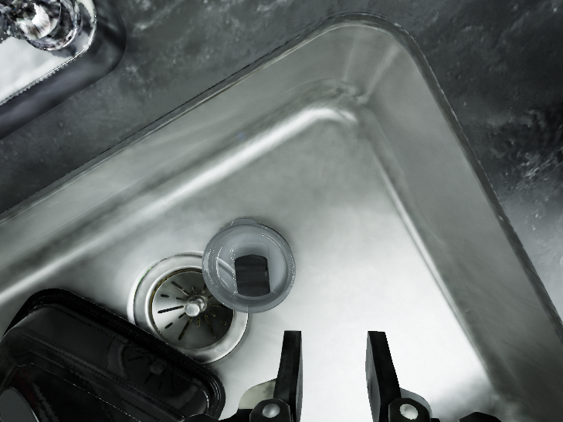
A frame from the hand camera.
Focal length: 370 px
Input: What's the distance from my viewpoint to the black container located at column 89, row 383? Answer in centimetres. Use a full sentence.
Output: From where the picture was taken, the black container located at column 89, row 383 is about 33.9 centimetres away.
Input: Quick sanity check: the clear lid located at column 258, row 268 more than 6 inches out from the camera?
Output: Yes.
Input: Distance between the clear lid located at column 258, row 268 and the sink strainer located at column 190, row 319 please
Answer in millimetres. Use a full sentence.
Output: A string stretched from the clear lid located at column 258, row 268 to the sink strainer located at column 190, row 319 would measure 109 millimetres.
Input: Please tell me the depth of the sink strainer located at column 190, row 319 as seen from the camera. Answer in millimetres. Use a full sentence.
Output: Measured from the camera, the sink strainer located at column 190, row 319 is 406 millimetres away.
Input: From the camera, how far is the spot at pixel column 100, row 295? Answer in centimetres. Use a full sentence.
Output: The range from the camera to the spot at pixel column 100, row 295 is 38.8 centimetres.
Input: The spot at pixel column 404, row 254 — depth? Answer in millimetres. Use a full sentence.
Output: The range from the camera to the spot at pixel column 404, row 254 is 349 millimetres.
